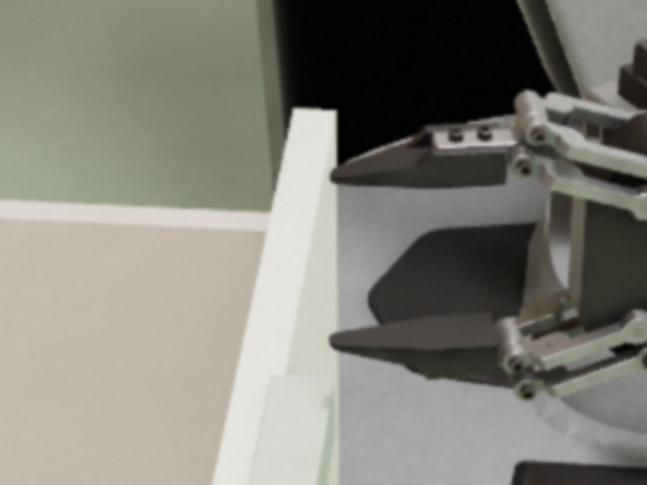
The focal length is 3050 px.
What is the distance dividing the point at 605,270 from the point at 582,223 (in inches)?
0.79

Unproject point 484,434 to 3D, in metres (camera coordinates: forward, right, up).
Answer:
(1.533, 0.080, -0.096)

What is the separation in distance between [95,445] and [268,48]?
27.80 inches

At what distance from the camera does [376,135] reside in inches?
77.29

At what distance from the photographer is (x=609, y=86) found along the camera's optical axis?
1128mm

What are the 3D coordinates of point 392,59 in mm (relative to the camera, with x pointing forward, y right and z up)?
(1930, 43, 116)

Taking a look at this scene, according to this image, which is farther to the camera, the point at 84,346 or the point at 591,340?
the point at 84,346

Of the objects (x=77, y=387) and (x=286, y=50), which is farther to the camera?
(x=286, y=50)

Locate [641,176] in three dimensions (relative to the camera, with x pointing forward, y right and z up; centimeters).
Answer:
(104.6, 10.9, 2.3)

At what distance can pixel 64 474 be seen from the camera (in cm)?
137.1

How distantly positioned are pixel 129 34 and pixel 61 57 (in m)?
0.062

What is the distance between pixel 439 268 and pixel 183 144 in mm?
655

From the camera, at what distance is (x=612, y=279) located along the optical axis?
1.075 meters

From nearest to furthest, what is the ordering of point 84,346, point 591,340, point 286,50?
1. point 591,340
2. point 84,346
3. point 286,50

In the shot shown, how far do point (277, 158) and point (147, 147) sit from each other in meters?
0.219

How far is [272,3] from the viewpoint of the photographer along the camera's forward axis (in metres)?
1.948

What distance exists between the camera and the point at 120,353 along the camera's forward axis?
1.331 meters

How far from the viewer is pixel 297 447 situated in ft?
3.592

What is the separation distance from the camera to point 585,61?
142.5 centimetres

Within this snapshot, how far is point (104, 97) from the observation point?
2341mm

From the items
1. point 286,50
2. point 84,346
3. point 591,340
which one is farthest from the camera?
point 286,50

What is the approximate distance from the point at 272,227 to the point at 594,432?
0.355m
